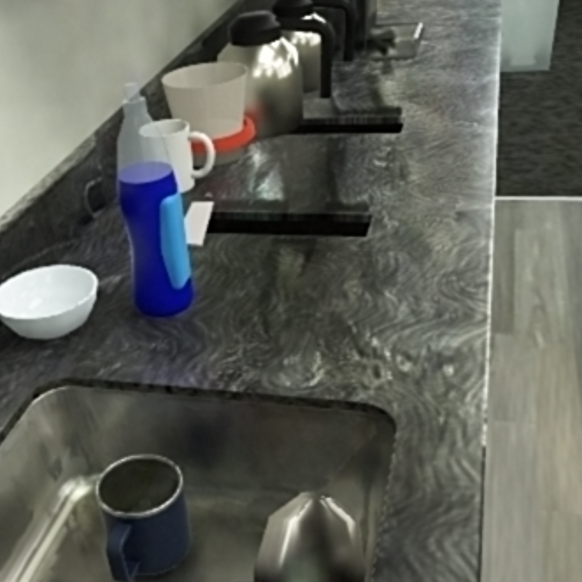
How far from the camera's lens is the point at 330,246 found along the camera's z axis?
1122 millimetres

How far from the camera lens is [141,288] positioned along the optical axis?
96.8 cm

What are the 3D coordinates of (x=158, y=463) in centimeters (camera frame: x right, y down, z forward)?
(-13.9, 18.2, 82.4)

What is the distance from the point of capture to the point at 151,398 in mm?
867

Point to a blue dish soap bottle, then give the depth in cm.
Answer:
[139,184], 90.2 cm

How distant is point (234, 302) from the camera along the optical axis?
1.004m

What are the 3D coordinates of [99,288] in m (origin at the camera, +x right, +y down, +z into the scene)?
(-0.255, -0.003, 1.056)

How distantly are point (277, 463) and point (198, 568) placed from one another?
0.143 metres

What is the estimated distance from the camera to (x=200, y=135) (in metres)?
1.292

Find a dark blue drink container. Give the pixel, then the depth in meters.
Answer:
(153, 495), 0.847 meters

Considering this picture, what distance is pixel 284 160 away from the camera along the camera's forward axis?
1.412 m

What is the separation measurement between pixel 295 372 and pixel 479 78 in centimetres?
104.9

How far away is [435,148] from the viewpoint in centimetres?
141.0

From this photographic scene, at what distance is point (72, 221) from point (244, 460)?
0.493m

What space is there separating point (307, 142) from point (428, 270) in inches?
20.08

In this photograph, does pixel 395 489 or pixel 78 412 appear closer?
pixel 395 489

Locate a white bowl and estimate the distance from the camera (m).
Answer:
(37, 298), 1.003 m

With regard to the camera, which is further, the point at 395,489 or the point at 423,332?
the point at 423,332

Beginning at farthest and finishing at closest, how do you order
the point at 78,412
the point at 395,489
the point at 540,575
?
the point at 540,575 > the point at 78,412 > the point at 395,489

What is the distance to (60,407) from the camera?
34.92 inches
